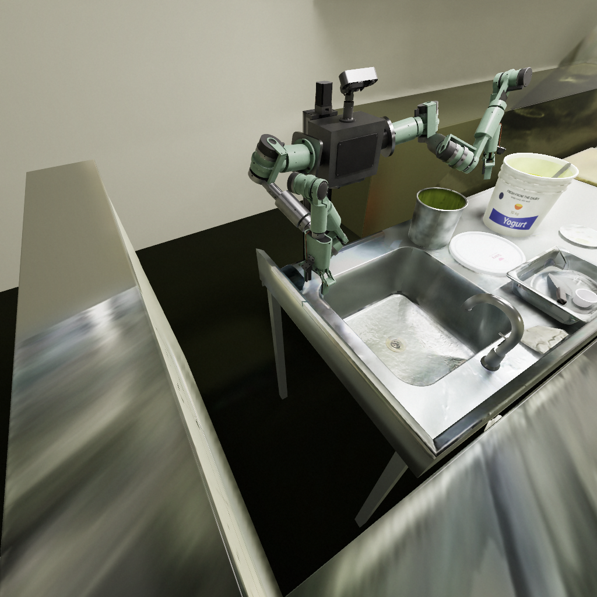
The round white disc @ (487, 248) lies at a distance from the white bucket @ (509, 206) of about 20 centimetres.
Measured in 3D, the distance from the surface at (387, 339) to the steel container @ (442, 213) is 54 centimetres.
The white bucket @ (509, 206) sits 126 centimetres from the camera.
A string stretched from the small white plate @ (580, 234) to the silver sink tap spout @ (511, 343) would measure 96 centimetres.
The depth of the silver sink tap spout @ (511, 343) is 78 centimetres.
